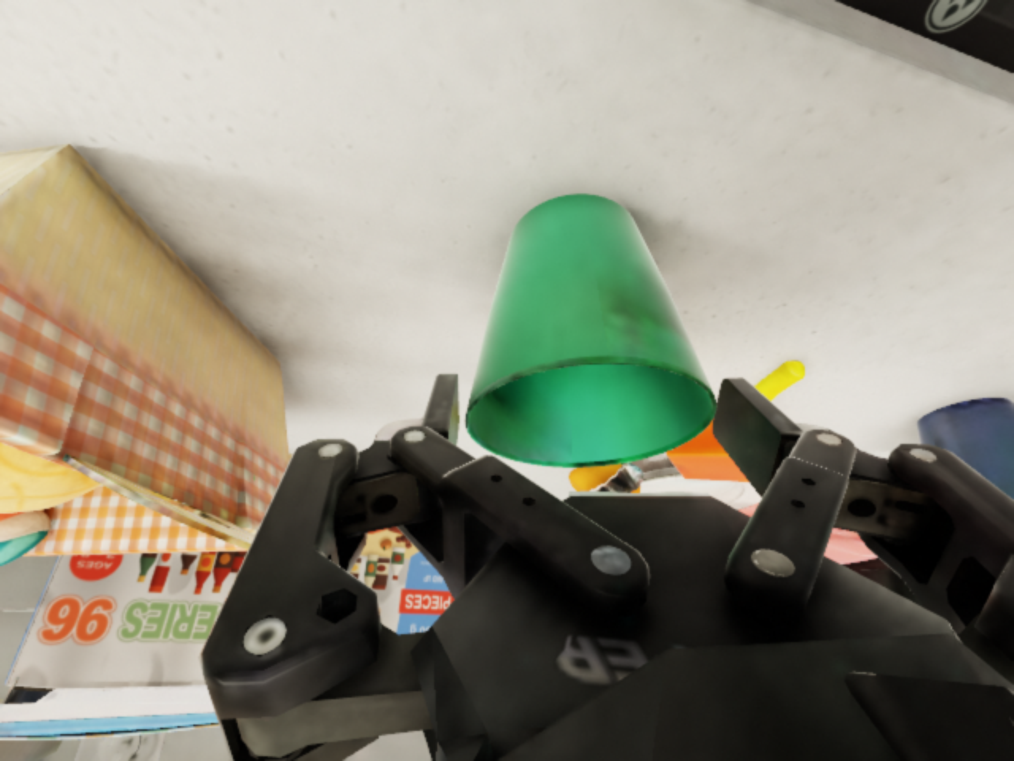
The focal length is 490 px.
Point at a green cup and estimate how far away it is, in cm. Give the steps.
Pixel: (623, 393)
Endpoints: (512, 231), (613, 464)
Apparent size = sqrt((613 - 512)^2 + (464 - 231)^2) = 254 px
True size ≈ 9.6 cm
Distance = focal length * true size / apparent size = 490 * 9.6 / 254 = 18.5 cm
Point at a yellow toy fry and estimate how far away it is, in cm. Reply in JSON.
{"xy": [780, 379], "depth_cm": 28.1}
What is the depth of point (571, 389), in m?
0.203
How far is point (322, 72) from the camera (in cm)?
14.0
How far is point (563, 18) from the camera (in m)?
0.128
